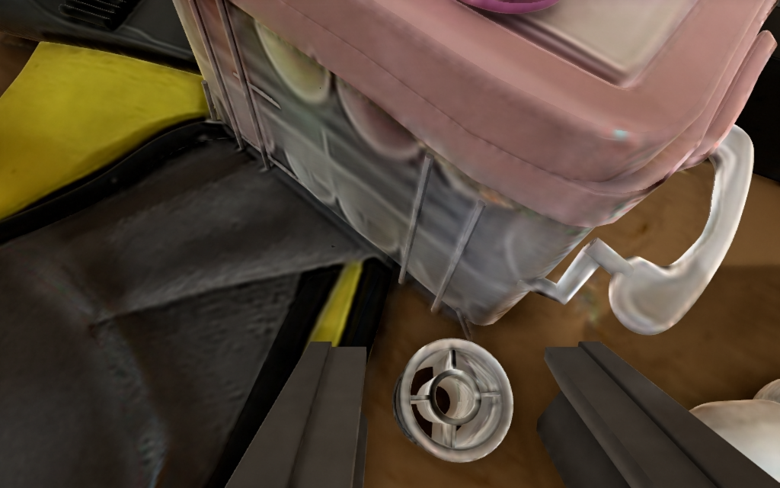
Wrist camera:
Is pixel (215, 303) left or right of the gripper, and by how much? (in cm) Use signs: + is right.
-6.6

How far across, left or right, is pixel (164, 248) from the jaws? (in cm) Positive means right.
-8.5

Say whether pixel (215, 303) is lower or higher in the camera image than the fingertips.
higher

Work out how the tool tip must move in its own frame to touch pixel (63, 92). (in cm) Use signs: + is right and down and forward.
-13.1, -7.1, 7.1

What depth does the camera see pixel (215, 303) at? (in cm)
11.2

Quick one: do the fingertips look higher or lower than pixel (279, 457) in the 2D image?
higher

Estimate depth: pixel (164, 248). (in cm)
11.9

